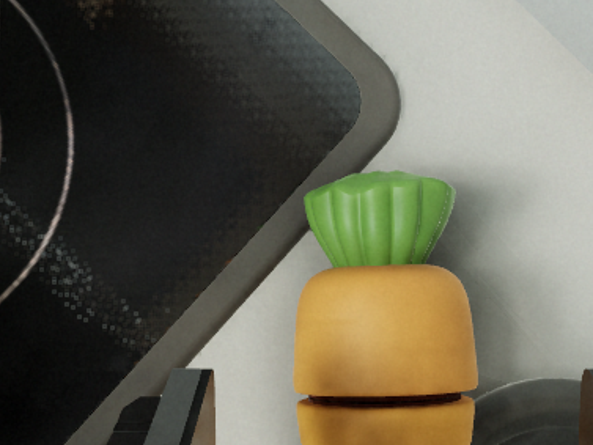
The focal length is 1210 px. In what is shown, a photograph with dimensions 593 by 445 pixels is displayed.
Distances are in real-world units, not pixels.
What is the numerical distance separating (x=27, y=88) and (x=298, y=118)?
59 millimetres

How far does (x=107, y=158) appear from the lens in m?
0.26

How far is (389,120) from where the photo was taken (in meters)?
0.27

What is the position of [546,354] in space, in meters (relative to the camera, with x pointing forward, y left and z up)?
(0.280, -0.058, -0.030)

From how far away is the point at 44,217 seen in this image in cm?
25.7

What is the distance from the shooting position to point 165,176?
26.3 centimetres

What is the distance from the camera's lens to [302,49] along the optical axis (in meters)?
0.27

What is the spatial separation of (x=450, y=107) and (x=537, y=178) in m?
0.03

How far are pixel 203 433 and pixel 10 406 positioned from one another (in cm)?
7.8

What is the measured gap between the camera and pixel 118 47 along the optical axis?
10.38 inches

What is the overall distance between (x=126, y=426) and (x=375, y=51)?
124mm

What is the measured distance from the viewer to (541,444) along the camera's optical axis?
0.30 meters

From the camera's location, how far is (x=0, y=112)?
10.13 inches

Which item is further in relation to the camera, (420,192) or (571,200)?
(571,200)

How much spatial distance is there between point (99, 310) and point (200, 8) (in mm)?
70

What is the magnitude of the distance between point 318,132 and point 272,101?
0.01 meters

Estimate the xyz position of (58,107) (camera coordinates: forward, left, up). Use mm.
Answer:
(260, 51, 25)

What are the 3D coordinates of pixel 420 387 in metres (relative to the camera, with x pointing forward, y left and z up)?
(0.234, -0.024, -0.032)

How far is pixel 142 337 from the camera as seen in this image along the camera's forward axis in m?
0.26
